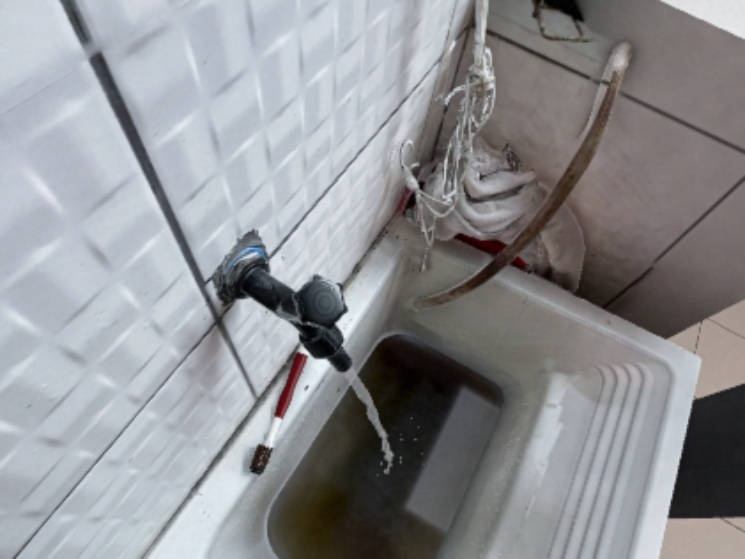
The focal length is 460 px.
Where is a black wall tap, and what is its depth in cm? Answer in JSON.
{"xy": [243, 271], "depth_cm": 29.1}
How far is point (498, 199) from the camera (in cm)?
57.9
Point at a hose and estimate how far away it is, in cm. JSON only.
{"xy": [613, 73], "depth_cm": 44.7}
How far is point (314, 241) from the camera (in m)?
0.411
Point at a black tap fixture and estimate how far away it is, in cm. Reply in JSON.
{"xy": [321, 310], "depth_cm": 25.7}
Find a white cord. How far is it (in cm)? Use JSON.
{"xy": [478, 92], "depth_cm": 41.5}
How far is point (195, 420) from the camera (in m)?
0.376
